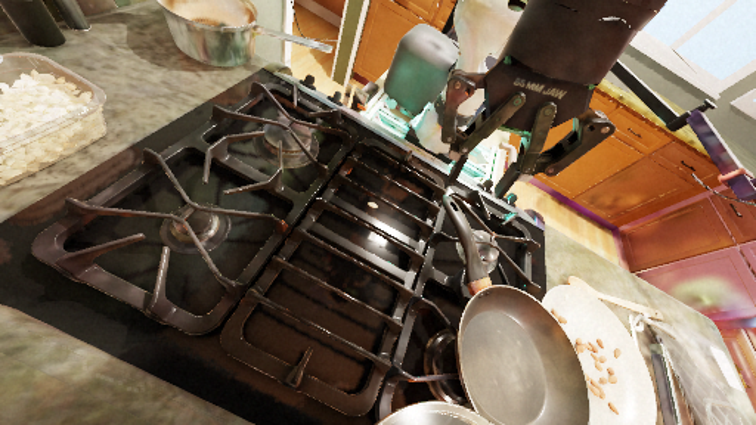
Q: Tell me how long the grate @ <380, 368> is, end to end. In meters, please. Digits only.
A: 0.455
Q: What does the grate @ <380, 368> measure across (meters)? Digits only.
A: 0.207
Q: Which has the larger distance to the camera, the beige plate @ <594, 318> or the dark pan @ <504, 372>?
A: beige plate
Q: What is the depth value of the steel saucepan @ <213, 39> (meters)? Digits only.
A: 0.498
